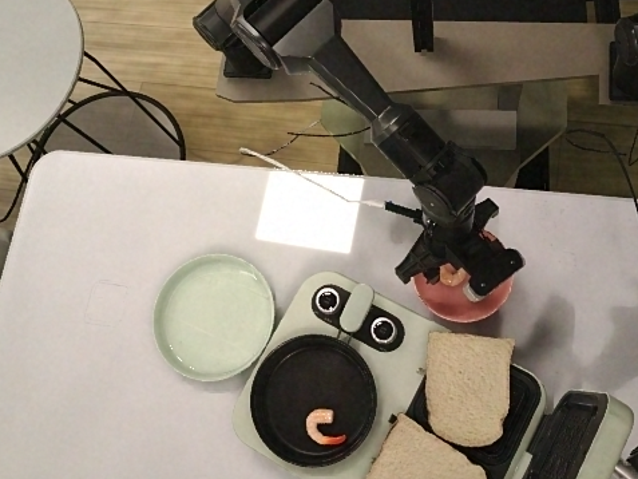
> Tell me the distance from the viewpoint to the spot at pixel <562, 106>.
146.2 cm
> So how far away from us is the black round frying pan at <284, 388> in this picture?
93.8 cm
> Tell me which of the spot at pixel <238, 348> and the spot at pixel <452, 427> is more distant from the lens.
The spot at pixel <238, 348>
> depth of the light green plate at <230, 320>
102.4 cm
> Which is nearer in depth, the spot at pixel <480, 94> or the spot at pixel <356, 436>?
The spot at pixel <356, 436>
